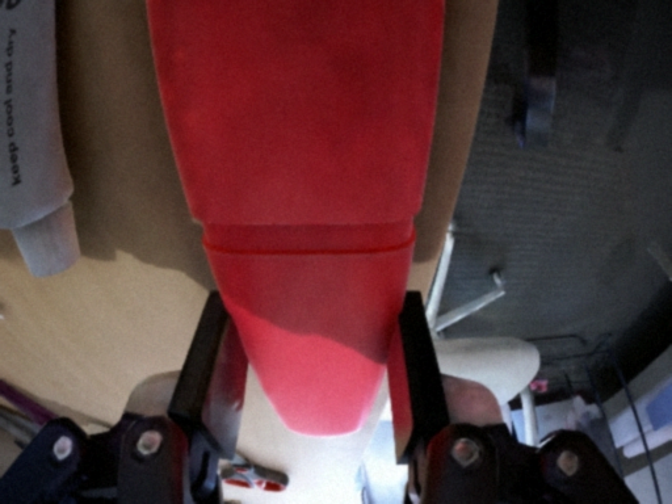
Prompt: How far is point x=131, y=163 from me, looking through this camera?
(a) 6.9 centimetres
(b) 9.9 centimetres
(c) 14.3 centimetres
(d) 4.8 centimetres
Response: (a)

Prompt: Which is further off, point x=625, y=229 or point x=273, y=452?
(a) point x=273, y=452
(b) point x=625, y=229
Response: (b)

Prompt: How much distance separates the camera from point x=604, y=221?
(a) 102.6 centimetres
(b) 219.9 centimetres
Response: (a)

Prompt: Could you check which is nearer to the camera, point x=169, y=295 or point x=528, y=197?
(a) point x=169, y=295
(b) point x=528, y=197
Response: (a)

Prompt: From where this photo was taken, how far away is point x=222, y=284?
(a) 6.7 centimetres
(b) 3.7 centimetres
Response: (a)

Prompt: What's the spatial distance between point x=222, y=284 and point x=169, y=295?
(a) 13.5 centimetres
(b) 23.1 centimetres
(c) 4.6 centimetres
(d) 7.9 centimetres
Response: (c)

